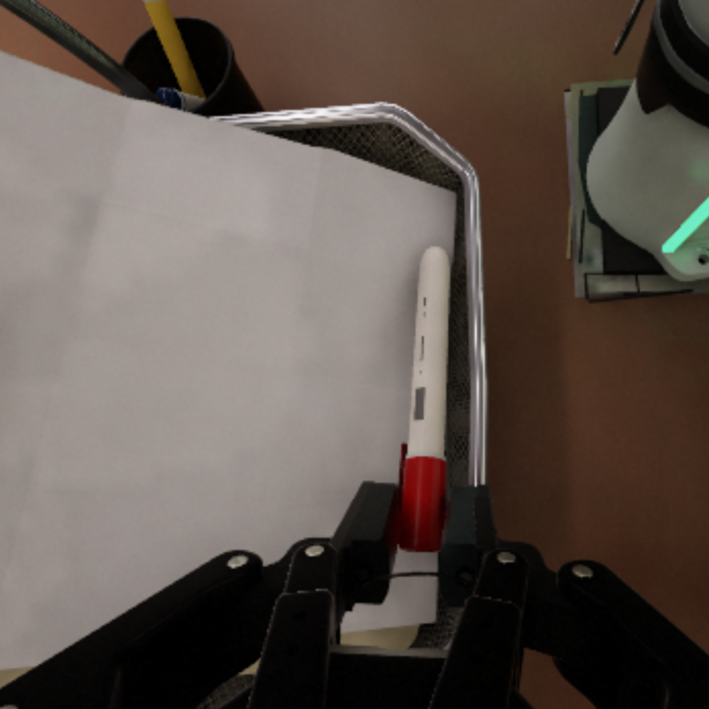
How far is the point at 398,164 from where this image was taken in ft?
0.777

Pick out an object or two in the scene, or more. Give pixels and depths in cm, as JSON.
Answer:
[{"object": "red capped pen", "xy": [437, 267], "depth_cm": 19.9}, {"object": "yellow pen", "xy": [182, 66], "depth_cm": 39.2}]

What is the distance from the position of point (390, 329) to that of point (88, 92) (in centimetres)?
14.9

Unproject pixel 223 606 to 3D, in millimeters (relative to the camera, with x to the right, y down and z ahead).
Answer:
(-30, 64, 111)

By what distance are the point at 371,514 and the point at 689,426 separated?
11.34 inches

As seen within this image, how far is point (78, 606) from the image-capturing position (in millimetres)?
157

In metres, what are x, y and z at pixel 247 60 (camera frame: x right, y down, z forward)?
(-0.092, -0.291, 0.501)

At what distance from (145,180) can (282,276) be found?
0.062m

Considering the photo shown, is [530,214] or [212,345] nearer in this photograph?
[212,345]

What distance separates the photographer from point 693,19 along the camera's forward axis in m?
0.204

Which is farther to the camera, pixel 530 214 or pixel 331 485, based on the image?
pixel 530 214

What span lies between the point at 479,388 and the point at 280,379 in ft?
0.282

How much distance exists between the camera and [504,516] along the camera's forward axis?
30.7cm

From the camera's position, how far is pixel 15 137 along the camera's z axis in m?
0.192

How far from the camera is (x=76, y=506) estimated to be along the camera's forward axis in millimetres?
165

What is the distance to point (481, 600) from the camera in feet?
0.276

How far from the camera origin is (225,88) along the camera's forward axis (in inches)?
14.15
